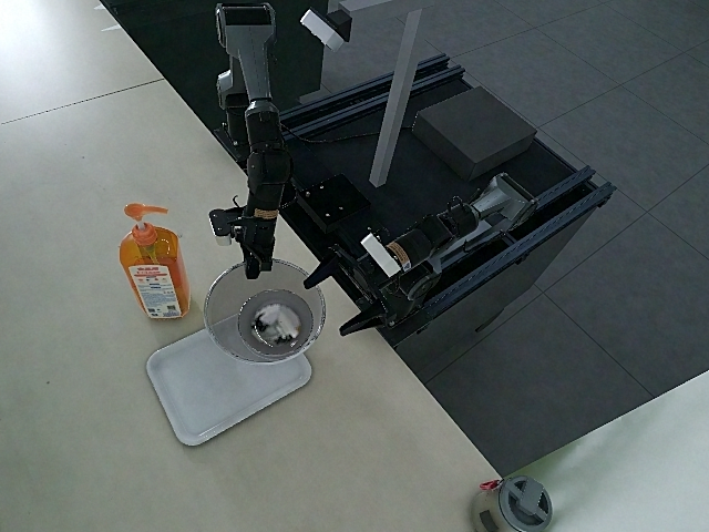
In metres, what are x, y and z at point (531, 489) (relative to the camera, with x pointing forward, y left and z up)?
(0.711, -0.263, -0.333)

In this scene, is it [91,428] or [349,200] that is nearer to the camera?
[91,428]

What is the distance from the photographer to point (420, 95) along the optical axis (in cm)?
146.9

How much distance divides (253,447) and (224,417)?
0.244 feet

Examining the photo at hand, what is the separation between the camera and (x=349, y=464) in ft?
2.74

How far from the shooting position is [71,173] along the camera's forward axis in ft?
3.65

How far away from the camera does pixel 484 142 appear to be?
1.27 metres

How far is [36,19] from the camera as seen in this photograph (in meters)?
1.44

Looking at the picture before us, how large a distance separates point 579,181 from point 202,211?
0.99 m

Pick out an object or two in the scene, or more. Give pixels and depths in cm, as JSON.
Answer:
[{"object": "flask", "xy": [505, 511], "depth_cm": 69.6}, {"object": "box", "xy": [482, 128], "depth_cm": 130.7}, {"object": "orange soap bottle", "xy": [156, 265], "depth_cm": 78.9}]

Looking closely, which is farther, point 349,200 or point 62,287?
point 349,200

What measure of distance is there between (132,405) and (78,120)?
78.5 centimetres

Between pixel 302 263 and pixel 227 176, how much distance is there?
31.3cm

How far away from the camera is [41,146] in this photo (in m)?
1.15

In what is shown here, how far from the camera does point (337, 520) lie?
0.78 metres

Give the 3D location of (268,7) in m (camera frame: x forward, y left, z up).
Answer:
(0.819, 0.147, 0.444)

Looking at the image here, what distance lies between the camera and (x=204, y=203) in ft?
3.67
